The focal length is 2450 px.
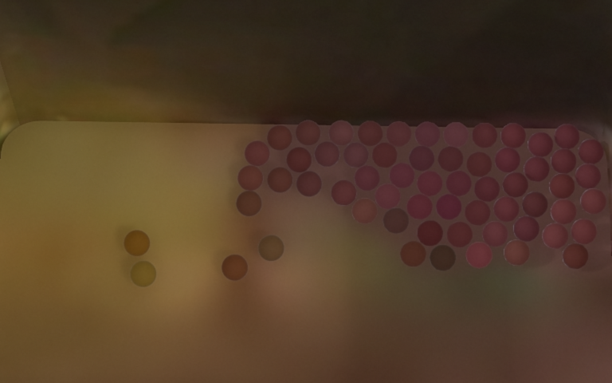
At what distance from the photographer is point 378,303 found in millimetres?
679

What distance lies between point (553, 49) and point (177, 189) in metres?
0.113

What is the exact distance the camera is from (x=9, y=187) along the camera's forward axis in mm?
693

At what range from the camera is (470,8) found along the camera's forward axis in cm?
65.6

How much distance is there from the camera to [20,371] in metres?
0.665

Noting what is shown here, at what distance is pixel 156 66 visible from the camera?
2.232 ft

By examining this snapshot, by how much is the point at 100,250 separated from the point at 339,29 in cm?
9.2

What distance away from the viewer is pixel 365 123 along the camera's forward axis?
2.296 feet

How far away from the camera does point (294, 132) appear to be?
70.6 centimetres

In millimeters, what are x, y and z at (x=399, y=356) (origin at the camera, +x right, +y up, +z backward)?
(26, -45, -671)

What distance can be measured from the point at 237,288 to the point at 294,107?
0.056 meters

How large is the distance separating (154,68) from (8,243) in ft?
0.209

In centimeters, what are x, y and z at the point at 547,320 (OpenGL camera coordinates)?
(6.7, -3.6, -67.8)

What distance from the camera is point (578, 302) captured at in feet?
2.234

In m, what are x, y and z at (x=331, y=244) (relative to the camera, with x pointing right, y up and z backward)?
(0.007, -0.015, -0.687)

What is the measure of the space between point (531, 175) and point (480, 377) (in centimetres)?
6.3

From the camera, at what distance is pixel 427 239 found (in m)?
0.683
